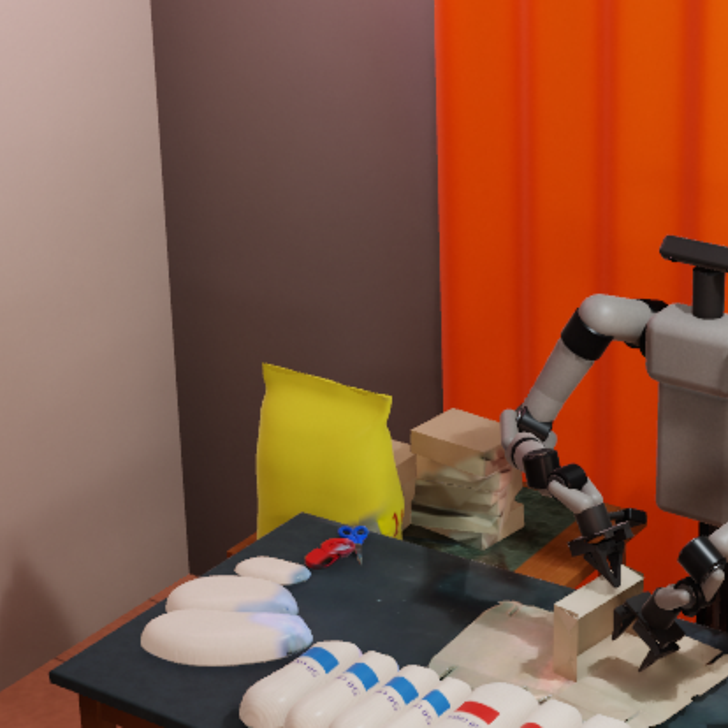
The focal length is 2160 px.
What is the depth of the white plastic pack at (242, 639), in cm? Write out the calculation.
Physical size ≈ 29.9 cm
Opposite edges: (142, 634), (311, 643)
Size in pixels = √((311 - 142)² + (643 - 634)²) = 169 px
Depth = focal length × physical size / size in pixels = 2160 × 29.9 / 169 = 382.2 cm
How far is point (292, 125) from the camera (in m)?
5.127
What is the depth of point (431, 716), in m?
3.555
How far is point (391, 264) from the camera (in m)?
5.096
